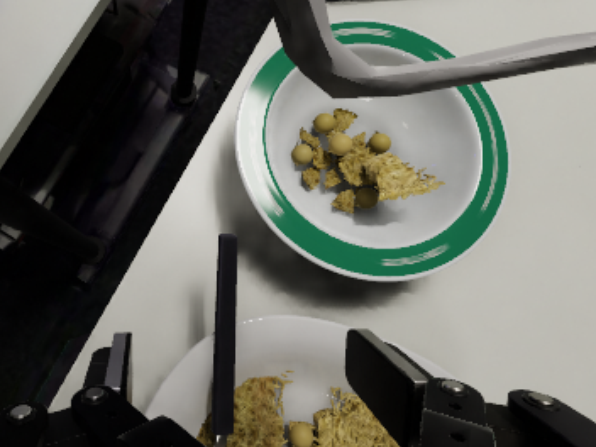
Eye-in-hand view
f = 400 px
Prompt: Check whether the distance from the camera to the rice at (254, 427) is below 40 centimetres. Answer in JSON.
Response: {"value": true}

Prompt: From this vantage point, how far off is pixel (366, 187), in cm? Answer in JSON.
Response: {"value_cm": 31.0}

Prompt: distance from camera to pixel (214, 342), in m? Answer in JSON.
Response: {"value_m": 0.217}

